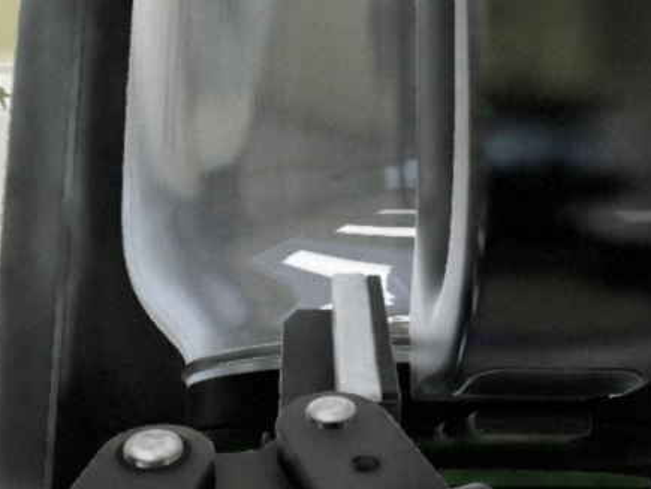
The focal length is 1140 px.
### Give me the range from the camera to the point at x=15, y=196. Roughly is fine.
About 10 in.

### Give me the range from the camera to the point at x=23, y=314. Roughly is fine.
About 10 in.

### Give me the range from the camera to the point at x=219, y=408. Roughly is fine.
About 9 in.

